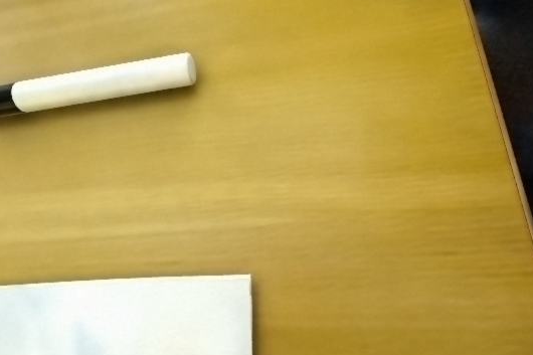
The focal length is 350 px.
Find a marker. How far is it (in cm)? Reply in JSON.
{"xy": [24, 100], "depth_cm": 20.4}
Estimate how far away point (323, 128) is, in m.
0.17
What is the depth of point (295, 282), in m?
0.16
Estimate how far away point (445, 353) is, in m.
0.14
